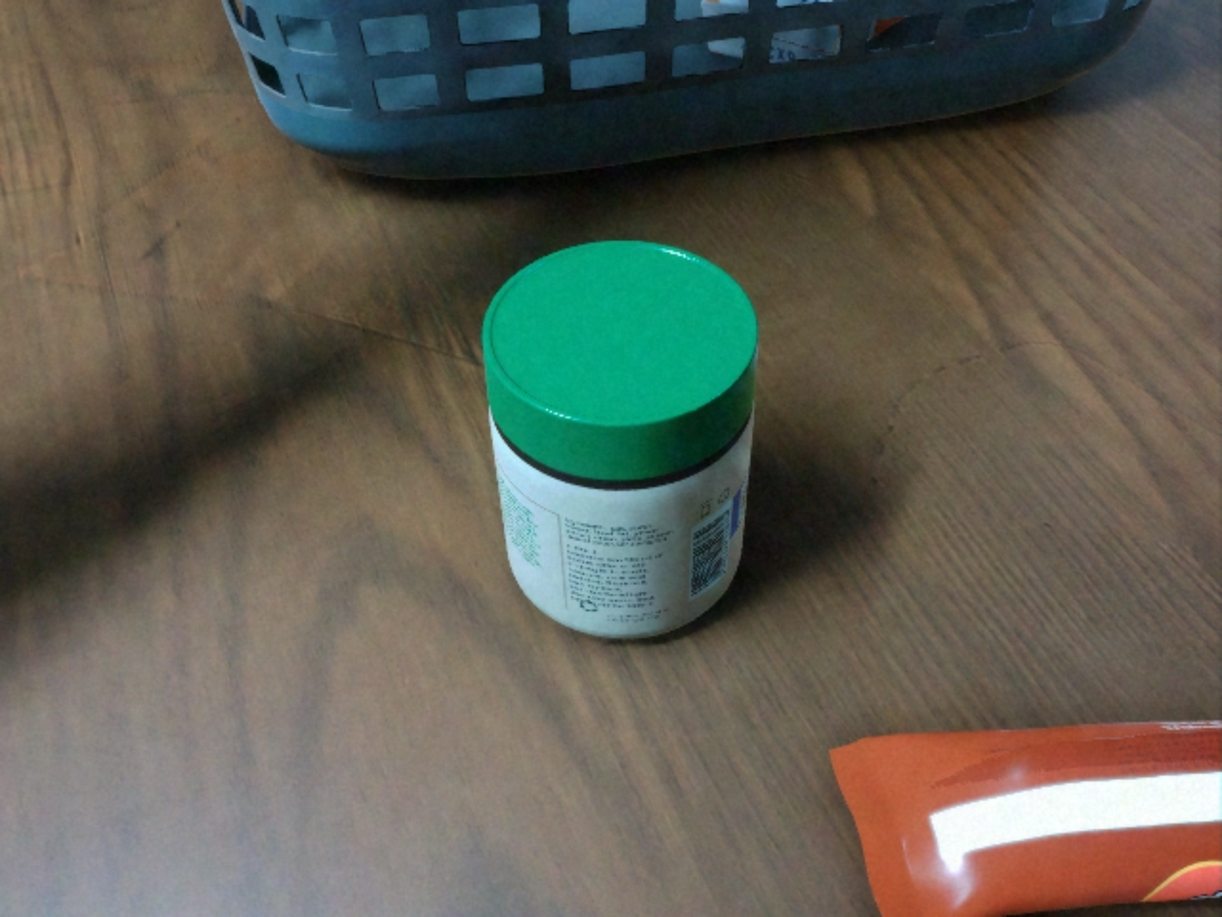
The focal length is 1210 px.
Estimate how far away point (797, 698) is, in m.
0.32
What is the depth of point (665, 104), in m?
0.44
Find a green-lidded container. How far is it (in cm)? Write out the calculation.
Position in the image: (669, 553)
Edge pixels: (504, 524), (744, 520)
Size in pixels = sqrt((744 - 504)**2 + (524 - 520)**2) = 240 px
Physical size ~ 6.2 cm
Distance from the camera = focal length * physical size / size in pixels = 1210 * 6.2 / 240 = 31.3 cm
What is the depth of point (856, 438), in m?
0.38
